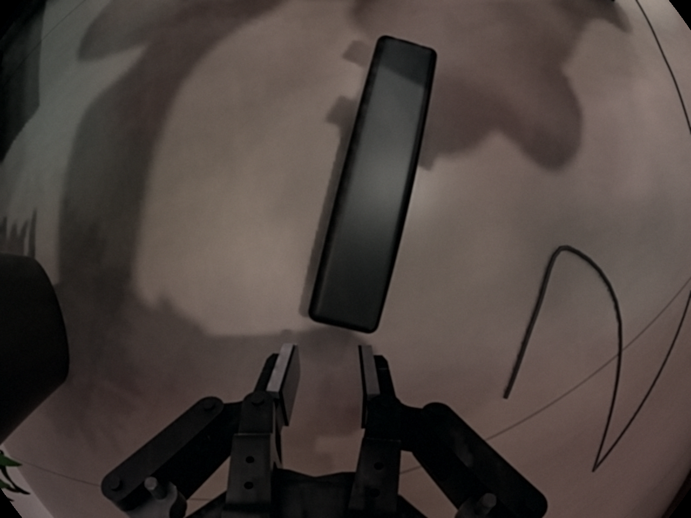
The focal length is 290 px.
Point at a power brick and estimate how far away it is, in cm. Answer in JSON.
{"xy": [340, 278], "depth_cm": 14.5}
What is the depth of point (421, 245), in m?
0.23
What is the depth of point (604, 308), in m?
0.24
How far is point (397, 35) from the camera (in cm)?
22.2
